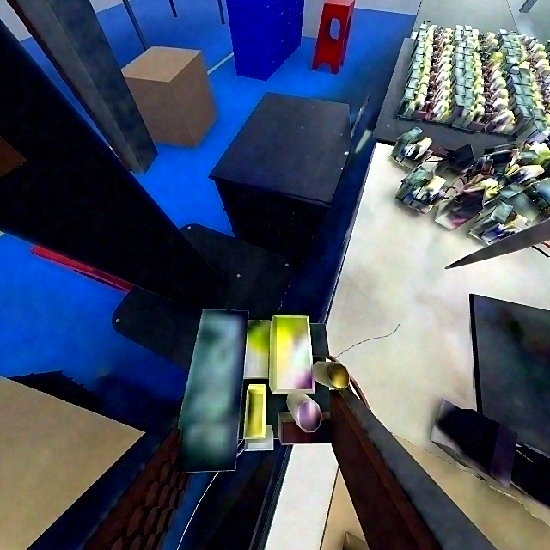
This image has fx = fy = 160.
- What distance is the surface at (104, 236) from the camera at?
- About 8.7in.
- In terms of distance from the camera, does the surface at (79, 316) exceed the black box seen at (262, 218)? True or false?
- True.
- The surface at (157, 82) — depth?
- About 44.5in.
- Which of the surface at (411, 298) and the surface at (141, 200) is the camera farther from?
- The surface at (141, 200).
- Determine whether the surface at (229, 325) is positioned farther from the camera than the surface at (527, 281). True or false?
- False.
